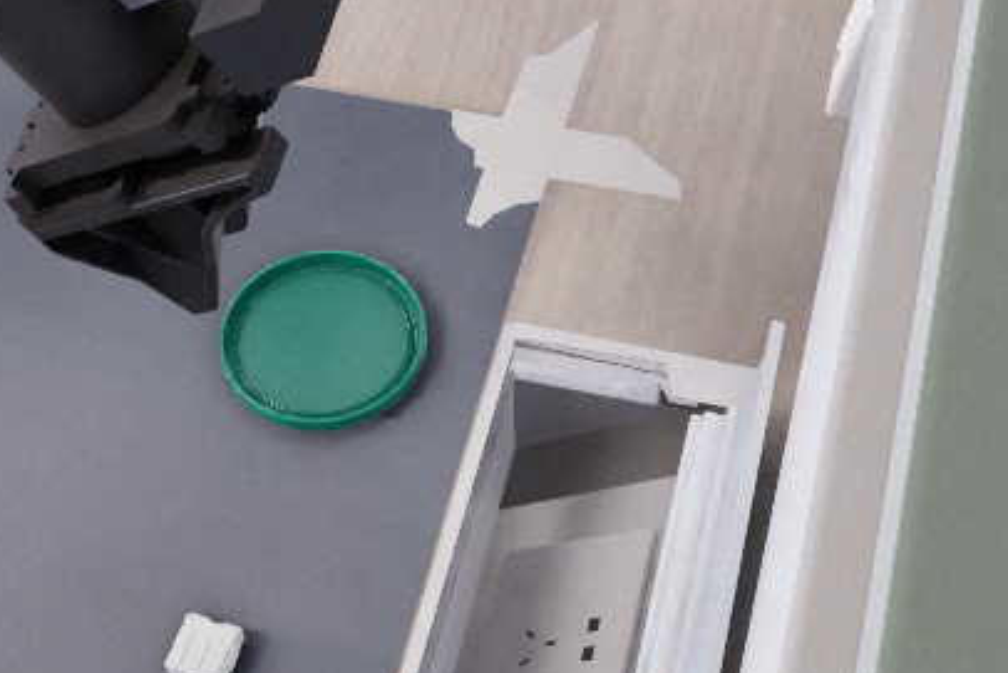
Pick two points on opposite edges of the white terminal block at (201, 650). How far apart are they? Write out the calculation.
Physical span ≈ 2.5 cm
Edges: (174, 641), (235, 662)
Apparent span = √((235 - 174)² + (662 - 641)²) = 65 px
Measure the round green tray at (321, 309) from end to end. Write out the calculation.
Physical span ≈ 9.2 cm
Edges: (219, 341), (427, 341)
Apparent span = 427 - 219 = 208 px
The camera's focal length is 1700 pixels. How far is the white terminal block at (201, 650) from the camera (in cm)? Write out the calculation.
Distance from the camera = focal length × physical span / apparent span = 1700 × 2.5 / 65 = 65.4 cm
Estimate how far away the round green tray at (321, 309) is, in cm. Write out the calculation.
Distance from the camera = focal length × physical span / apparent span = 1700 × 9.2 / 208 = 75.2 cm
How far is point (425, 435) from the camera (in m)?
0.726
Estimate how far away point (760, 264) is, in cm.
75.9
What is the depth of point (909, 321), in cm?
26.6
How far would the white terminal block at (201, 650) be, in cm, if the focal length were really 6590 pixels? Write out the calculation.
Distance from the camera = focal length × physical span / apparent span = 6590 × 2.5 / 65 = 253.5 cm
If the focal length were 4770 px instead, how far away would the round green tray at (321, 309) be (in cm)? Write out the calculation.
Distance from the camera = focal length × physical span / apparent span = 4770 × 9.2 / 208 = 211.0 cm
